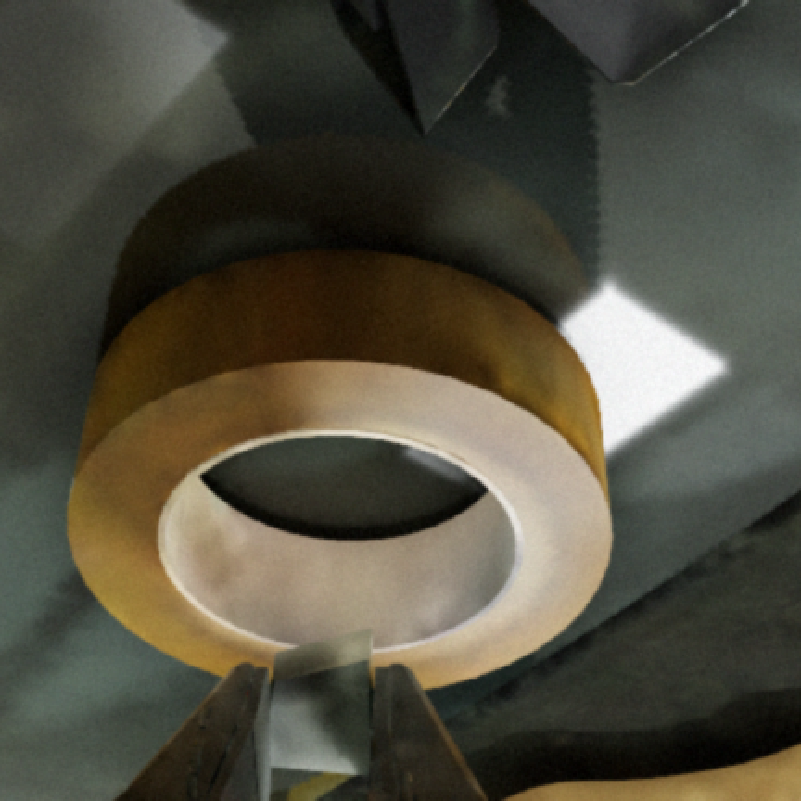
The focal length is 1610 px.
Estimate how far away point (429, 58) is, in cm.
10.9
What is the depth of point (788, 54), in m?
0.13
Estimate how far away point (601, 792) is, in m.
0.20
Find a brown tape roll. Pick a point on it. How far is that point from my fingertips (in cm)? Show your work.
Where the fingertips would meet: pixel (317, 649), depth ~ 14.1 cm
Brown tape roll: pixel (243, 586), depth ~ 16.4 cm
Forward = object depth - fingertip depth = 16.4 - 14.1 = 2.3 cm
Right of the fingertips ~ -0.9 cm
Down from the fingertips ~ -0.3 cm
Total distance = sqrt(forward**2 + right**2 + down**2) = sqrt(2.3**2 + (-0.9)**2 + (-0.3)**2) = 2.5 cm
